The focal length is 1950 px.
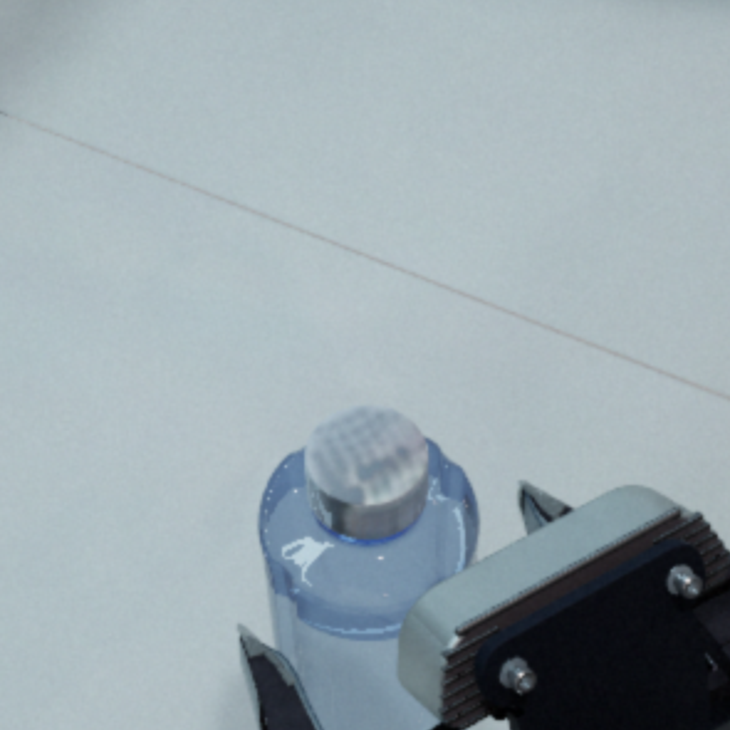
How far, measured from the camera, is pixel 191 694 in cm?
74.6

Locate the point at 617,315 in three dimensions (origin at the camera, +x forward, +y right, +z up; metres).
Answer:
(0.854, 0.109, 0.021)

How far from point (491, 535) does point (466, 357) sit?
9.0 centimetres

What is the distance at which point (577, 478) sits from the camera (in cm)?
80.2

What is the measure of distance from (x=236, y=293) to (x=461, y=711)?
0.454 meters

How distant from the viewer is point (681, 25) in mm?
962

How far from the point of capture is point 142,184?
2.975ft

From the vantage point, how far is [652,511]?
44.7 centimetres

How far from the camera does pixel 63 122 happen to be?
93.2 cm

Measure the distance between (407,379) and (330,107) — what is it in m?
0.167

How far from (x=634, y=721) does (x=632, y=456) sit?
363 mm

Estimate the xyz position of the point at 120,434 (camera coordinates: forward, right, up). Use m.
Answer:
(0.821, -0.103, -0.029)

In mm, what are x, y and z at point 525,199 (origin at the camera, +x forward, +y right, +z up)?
(896, 73, 76)

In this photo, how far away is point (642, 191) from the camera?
897 mm

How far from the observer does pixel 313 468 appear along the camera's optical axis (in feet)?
1.724

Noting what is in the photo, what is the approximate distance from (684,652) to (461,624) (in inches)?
2.28

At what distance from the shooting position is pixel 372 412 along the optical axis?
536 mm
